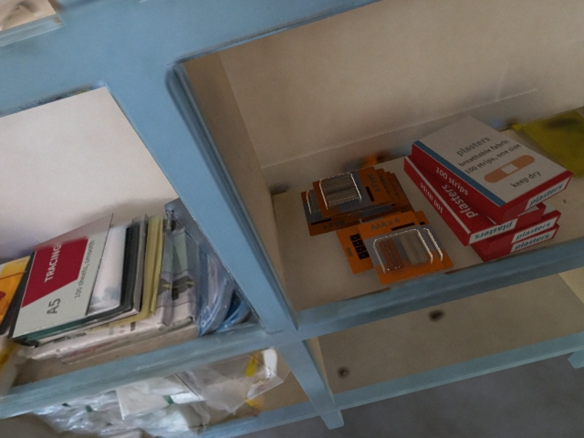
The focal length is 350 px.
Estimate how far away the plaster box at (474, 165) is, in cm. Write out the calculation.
Actual size ≈ 16.6 cm
Edge pixels: (424, 137), (541, 202)
Size in the image = √((541 - 424)² + (202 - 137)²) = 134 px
Distance from the camera = focal length · actual size / size in the image = 350 · 16.6 / 134 = 43.4 cm
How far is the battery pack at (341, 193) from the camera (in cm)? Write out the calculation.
Actual size ≈ 10.2 cm
Edge pixels: (317, 200), (381, 183)
Size in the image = √((381 - 317)² + (200 - 183)²) = 66 px
Distance from the camera = focal length · actual size / size in the image = 350 · 10.2 / 66 = 54.1 cm
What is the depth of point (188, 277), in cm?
50.4
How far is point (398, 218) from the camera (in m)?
0.502
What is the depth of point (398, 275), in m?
0.444
